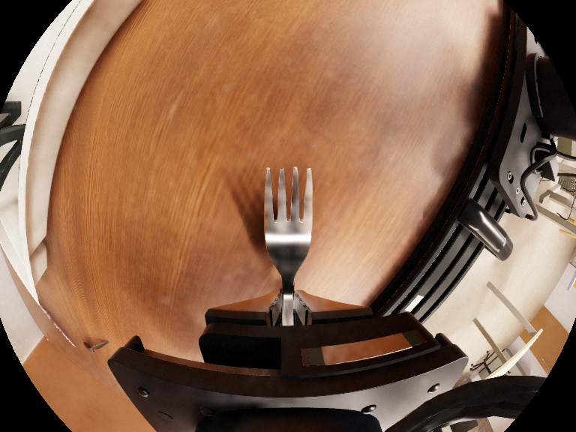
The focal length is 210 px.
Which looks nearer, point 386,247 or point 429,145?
point 429,145

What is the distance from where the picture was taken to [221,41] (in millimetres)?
87

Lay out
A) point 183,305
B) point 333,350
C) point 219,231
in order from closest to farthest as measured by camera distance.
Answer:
point 333,350, point 219,231, point 183,305

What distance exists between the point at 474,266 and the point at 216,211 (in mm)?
1769

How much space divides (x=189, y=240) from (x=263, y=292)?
67 mm

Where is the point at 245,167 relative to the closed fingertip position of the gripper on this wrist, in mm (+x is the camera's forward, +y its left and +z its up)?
(-19, 24, 84)

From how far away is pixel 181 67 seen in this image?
91mm

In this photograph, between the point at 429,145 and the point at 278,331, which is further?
the point at 429,145

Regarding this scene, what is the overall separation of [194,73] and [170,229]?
0.102 m

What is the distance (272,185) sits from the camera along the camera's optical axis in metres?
0.121

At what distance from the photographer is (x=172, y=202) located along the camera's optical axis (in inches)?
4.85

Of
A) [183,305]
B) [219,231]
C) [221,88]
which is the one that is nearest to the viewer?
[221,88]

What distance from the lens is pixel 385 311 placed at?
0.138 m

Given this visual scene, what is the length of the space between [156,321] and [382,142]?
254 mm

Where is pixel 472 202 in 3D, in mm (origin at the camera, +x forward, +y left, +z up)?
(100, -121, 9)

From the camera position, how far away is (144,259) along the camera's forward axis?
14.0cm

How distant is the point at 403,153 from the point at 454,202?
0.186 feet

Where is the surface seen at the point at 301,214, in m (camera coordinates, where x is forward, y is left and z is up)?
(0.128, -0.008, 0.001)

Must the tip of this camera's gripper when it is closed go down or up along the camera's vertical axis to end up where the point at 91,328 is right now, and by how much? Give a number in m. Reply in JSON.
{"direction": "down", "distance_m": 0.125}

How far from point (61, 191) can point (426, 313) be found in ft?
1.192

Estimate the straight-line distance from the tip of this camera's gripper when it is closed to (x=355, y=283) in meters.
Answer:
0.053

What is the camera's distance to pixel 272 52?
3.60 inches

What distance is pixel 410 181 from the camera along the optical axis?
0.120 meters

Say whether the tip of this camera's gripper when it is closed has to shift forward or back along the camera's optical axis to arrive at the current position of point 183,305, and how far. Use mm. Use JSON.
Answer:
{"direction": "forward", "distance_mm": 23}

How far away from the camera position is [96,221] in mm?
128

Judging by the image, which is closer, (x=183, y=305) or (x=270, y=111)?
(x=270, y=111)

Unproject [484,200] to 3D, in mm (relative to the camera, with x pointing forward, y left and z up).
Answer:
(104, -142, 11)
